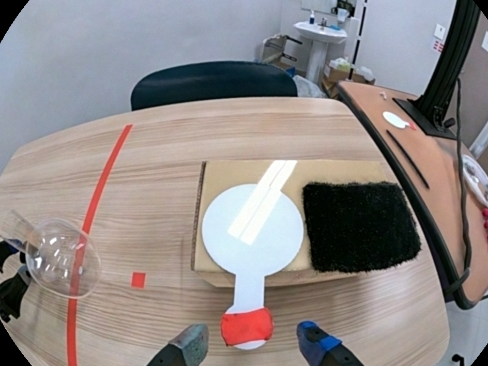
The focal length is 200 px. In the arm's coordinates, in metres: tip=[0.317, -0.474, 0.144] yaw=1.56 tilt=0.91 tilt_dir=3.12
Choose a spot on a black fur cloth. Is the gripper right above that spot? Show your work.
Black fur cloth: at (368, 220)
Spot straight below the gripper: (251, 316)
Offset right in the image ≈ 0.090 m
Offset up in the image ≈ 0.062 m
Image right, in the arm's axes = (cos(yaw), sin(yaw)) = (cos(1.56), sin(1.56)) = (0.011, 1.000)
Image up, in the arm's axes = (-sin(yaw), cos(yaw)) = (-1.000, 0.011)
Move = offset right × image right + offset up × image up = 0.090 × (0.011, 1.000) + 0.062 × (-1.000, 0.011) = (-0.061, 0.091) m
Target = tip + move = (0.317, -0.474) + (-0.061, 0.091) = (0.256, -0.383) m
Distance to move = √((-0.061)² + 0.091²) = 0.110 m
Lined up (within 0.02 m)? 0.110 ≥ 0.02, so no
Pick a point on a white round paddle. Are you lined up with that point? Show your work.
White round paddle: at (270, 223)
Spot straight below the gripper: (251, 316)
Offset right in the image ≈ 0.013 m
Offset up in the image ≈ 0.065 m
Image right, in the arm's axes = (cos(yaw), sin(yaw)) = (cos(1.56), sin(1.56)) = (0.011, 1.000)
Image up, in the arm's axes = (-sin(yaw), cos(yaw)) = (-1.000, 0.011)
Move = offset right × image right + offset up × image up = 0.013 × (0.011, 1.000) + 0.065 × (-1.000, 0.011) = (-0.065, 0.014) m
Target = tip + move = (0.317, -0.474) + (-0.065, 0.014) = (0.252, -0.460) m
Distance to move = √((-0.065)² + 0.014²) = 0.066 m
Lined up (within 0.02 m)? 0.066 ≥ 0.02, so no
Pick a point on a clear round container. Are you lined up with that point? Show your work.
Clear round container: at (58, 242)
Spot straight below the gripper: (251, 316)
Offset right in the image ≈ -0.202 m
Offset up in the image ≈ 0.035 m
Image right, in the arm's axes = (cos(yaw), sin(yaw)) = (cos(1.56), sin(1.56)) = (0.011, 1.000)
Image up, in the arm's axes = (-sin(yaw), cos(yaw)) = (-1.000, 0.011)
Move = offset right × image right + offset up × image up = -0.202 × (0.011, 1.000) + 0.035 × (-1.000, 0.011) = (-0.037, -0.202) m
Target = tip + move = (0.317, -0.474) + (-0.037, -0.202) = (0.280, -0.676) m
Distance to move = √((-0.037)² + (-0.202)²) = 0.205 m
Lined up (within 0.02 m)? 0.205 ≥ 0.02, so no
